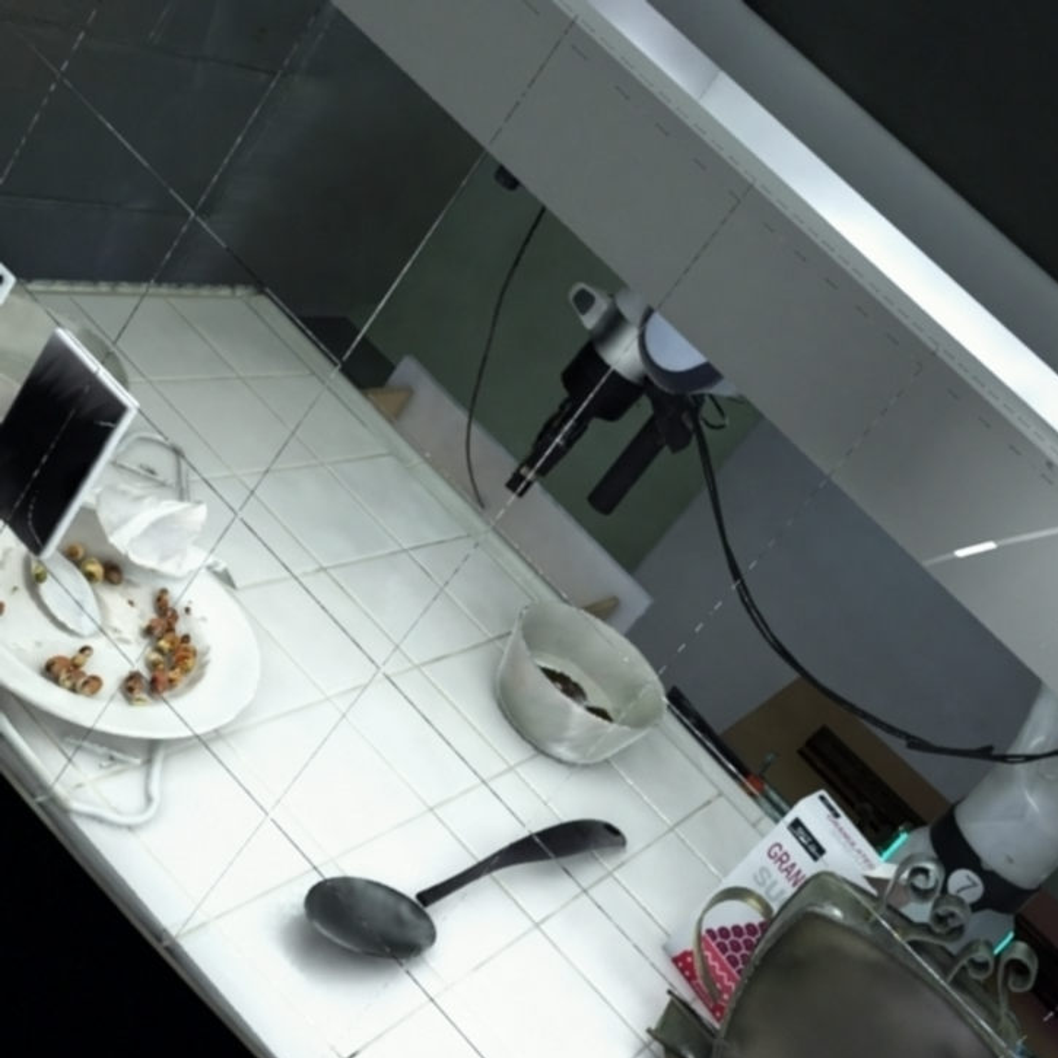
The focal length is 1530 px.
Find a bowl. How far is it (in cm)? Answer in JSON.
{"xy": [549, 689], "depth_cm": 117.9}
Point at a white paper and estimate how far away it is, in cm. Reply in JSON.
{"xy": [133, 530], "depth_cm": 96.8}
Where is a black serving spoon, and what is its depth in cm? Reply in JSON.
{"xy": [378, 911], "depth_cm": 96.8}
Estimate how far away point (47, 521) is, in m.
0.84
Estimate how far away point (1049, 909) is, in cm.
197.7
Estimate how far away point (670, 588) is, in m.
2.83
